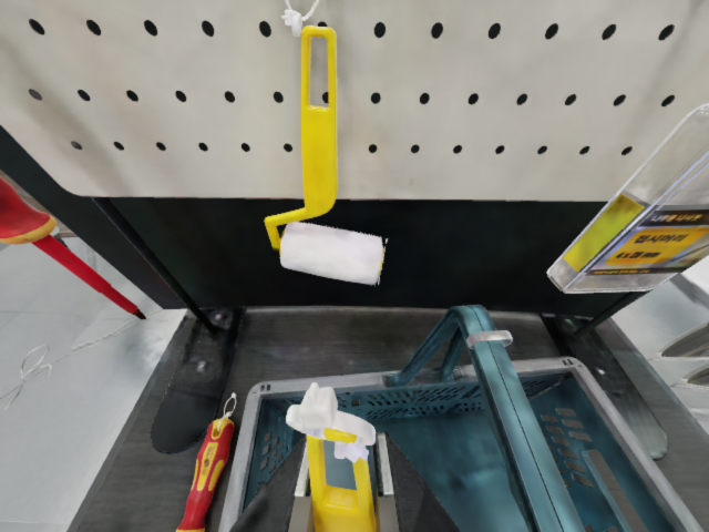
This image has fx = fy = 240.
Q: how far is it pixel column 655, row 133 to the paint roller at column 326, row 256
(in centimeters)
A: Around 23.2 cm, point to point.
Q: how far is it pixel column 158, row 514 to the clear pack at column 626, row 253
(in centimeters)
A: Around 46.3 cm, point to point.
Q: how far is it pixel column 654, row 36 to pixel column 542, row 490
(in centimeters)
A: Around 21.7 cm, point to point.
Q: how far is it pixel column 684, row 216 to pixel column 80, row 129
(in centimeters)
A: Around 33.8 cm, point to point.
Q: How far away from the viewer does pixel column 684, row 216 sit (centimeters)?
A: Roughly 10.8 cm from the viewpoint.
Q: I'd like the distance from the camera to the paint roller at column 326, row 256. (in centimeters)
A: Depth: 18.3 cm.
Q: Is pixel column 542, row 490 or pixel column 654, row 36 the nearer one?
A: The nearer one is pixel column 542, row 490.
